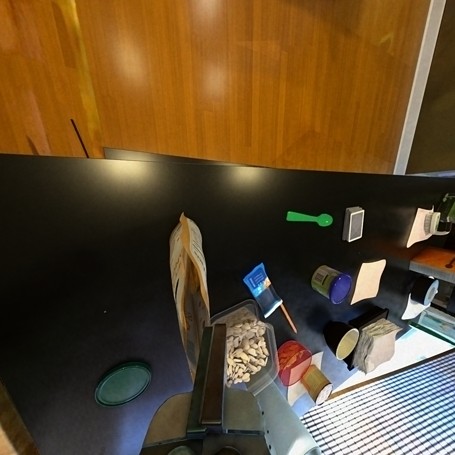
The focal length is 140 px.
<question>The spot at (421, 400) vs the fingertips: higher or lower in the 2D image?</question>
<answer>Lower.</answer>
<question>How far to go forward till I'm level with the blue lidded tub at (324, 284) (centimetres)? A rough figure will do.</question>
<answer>~29 cm.</answer>
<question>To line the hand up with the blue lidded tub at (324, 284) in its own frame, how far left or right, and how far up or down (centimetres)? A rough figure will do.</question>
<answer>Right 27 cm and down 16 cm.</answer>
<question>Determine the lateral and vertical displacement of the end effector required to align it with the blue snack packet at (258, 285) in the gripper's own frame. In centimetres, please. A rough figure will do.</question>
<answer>Right 8 cm and down 13 cm.</answer>
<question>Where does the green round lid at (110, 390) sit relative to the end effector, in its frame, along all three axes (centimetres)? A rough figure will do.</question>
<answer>Left 21 cm, down 27 cm and forward 13 cm.</answer>
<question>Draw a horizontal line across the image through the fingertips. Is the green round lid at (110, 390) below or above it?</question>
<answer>Below.</answer>
